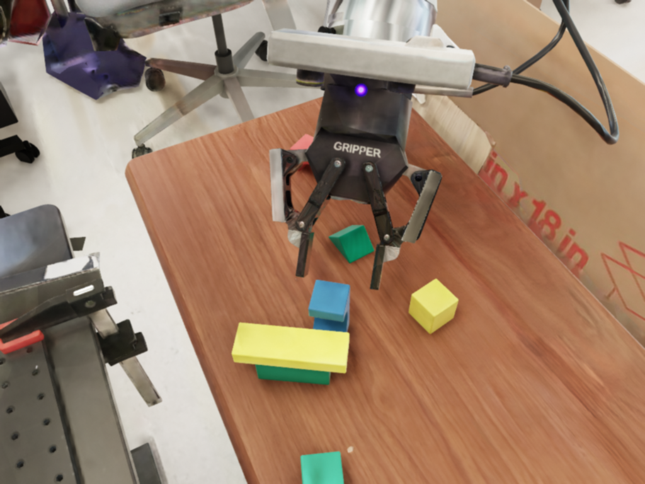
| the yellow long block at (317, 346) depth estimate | 0.450 m |
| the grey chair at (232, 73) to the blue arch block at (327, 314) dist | 1.415 m |
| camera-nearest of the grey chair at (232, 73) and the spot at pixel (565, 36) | the spot at pixel (565, 36) |
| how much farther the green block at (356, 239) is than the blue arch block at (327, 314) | 0.103 m |
